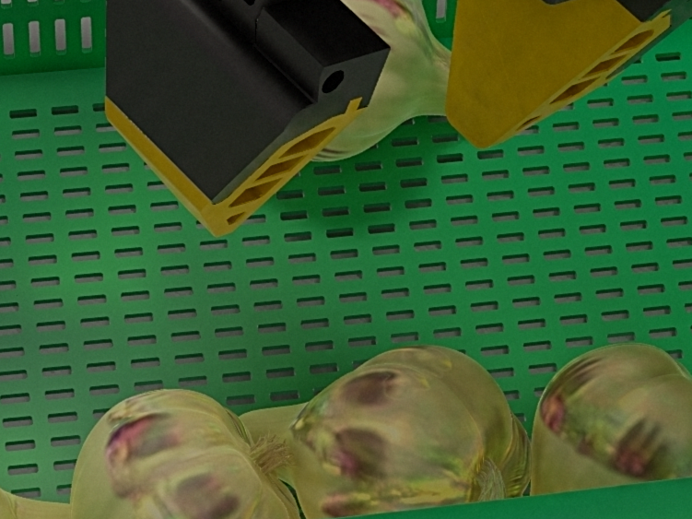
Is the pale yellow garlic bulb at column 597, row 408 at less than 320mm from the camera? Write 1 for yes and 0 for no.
0

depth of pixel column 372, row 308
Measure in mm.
830

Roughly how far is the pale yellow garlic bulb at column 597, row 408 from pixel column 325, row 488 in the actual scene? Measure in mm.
70

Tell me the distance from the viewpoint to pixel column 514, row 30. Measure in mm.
713

